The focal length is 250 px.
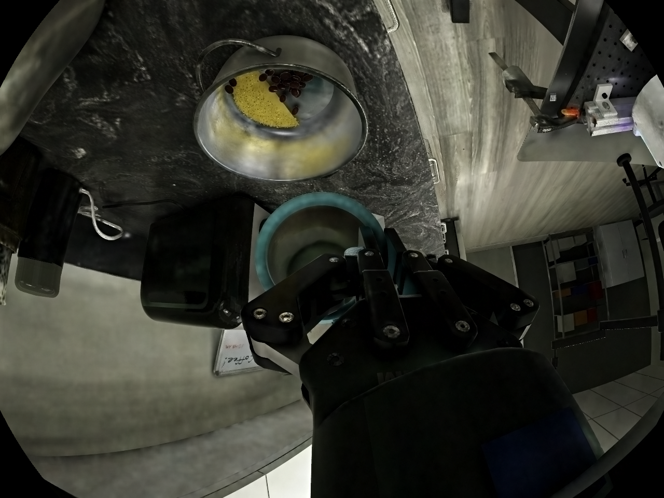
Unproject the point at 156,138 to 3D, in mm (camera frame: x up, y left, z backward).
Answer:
(117, 186, -207)

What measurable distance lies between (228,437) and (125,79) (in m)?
0.77

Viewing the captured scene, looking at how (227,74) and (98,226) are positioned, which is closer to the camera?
(227,74)

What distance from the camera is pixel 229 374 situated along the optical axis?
2.117 ft

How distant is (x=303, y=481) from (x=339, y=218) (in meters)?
0.55

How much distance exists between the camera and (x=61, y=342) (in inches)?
10.40

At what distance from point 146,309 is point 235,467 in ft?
1.24

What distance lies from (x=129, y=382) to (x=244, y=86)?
0.61 m

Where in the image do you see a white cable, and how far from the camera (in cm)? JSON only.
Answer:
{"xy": [89, 207], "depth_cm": 29.8}

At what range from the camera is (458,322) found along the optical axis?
77 mm

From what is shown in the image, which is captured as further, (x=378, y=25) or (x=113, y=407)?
(x=113, y=407)

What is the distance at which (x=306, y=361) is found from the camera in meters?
0.07

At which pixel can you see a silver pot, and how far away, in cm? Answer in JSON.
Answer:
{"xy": [259, 156], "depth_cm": 21.2}

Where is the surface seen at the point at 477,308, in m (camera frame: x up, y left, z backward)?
(-0.031, -0.076, -0.115)

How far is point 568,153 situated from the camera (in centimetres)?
37.4

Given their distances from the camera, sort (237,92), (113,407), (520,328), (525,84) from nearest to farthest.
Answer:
(520,328) < (237,92) < (525,84) < (113,407)

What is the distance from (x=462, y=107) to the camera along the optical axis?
1.11 m

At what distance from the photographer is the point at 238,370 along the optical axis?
0.68m

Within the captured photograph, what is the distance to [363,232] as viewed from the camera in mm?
157
